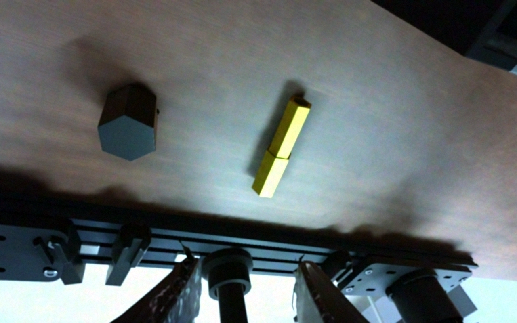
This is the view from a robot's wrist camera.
- In the gripper frame, what is the left/right and up/down move toward the dark hexagonal prism @ column 127, row 120? A rough figure will do.
- 7cm to the left / 2cm up
- How much farther forward along the tool axis is the plug spanner @ column 266, row 176 than the fingertips? A rough figure will do.
- 15cm
- My hand camera: how far up or down to the point at column 251, row 6 from my aim? A rough figure will do.
- 8cm up
- gap between jaw tips and the point at column 119, row 222? A rough figure will do.
- 20cm
